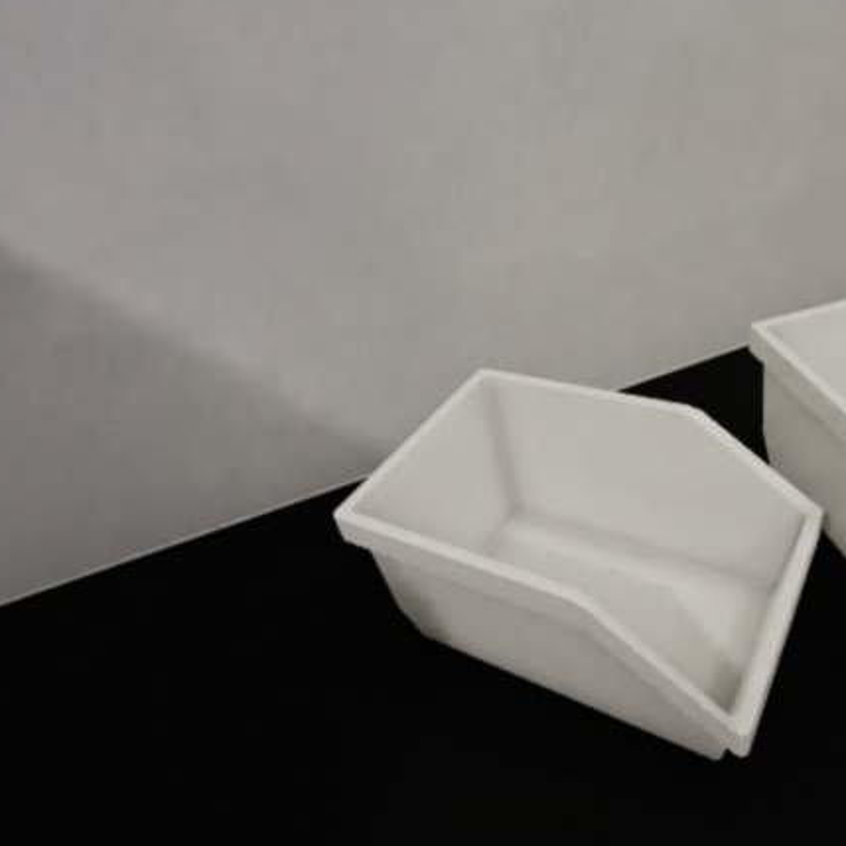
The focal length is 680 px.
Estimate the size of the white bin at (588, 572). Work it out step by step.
Actual size ~ 22.9 cm
Edge pixels: (396, 451), (790, 621)
Size in pixels = sqrt((790 - 396)**2 + (621 - 451)**2) = 429 px
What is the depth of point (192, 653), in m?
0.454
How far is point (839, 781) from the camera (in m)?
0.328
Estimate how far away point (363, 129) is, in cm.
42.9
